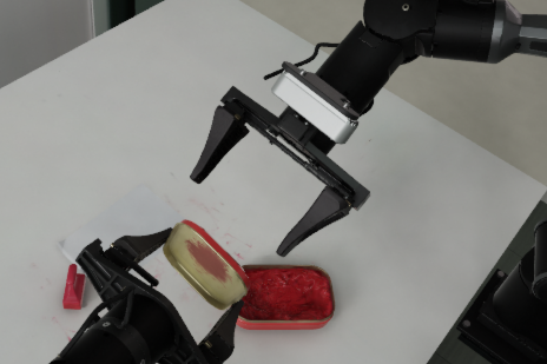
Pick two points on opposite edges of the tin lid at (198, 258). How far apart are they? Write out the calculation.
Actual size: about 8.7 cm
Edges: (171, 231), (240, 299)
Apparent size = sqrt((240 - 171)^2 + (299 - 231)^2) = 97 px
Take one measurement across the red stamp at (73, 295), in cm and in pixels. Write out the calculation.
Actual size: about 4.4 cm
Edges: (71, 309), (77, 273)
Apparent size = sqrt((77 - 71)^2 + (309 - 273)^2) = 36 px
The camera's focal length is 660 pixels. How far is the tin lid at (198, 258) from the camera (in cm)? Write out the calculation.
Distance from the camera = focal length * actual size / apparent size = 660 * 8.7 / 97 = 59.2 cm
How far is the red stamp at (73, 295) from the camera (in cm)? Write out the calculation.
Distance from the camera = focal length * actual size / apparent size = 660 * 4.4 / 36 = 80.7 cm
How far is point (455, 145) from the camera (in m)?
1.088
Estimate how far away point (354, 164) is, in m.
1.032
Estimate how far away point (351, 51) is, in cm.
59.2
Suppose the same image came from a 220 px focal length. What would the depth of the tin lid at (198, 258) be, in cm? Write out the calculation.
Distance from the camera = focal length * actual size / apparent size = 220 * 8.7 / 97 = 19.7 cm
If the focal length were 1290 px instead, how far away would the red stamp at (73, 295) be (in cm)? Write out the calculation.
Distance from the camera = focal length * actual size / apparent size = 1290 * 4.4 / 36 = 157.7 cm
